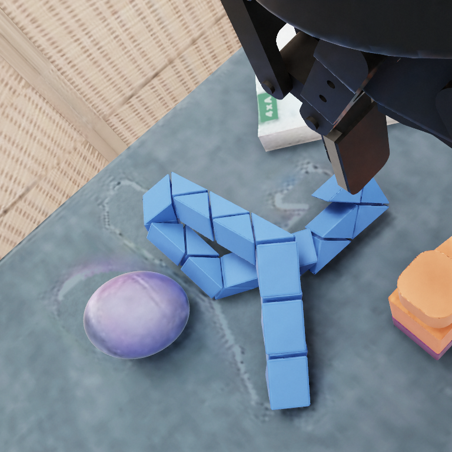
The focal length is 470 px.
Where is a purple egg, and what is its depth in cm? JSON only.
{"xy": [112, 318], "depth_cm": 29.1}
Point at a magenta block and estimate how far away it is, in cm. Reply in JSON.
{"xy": [395, 321], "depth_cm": 26.9}
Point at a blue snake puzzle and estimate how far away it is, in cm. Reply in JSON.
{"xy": [281, 264], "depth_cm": 26.9}
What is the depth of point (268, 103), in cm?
36.3
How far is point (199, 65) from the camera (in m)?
1.131
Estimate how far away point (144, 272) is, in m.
0.313
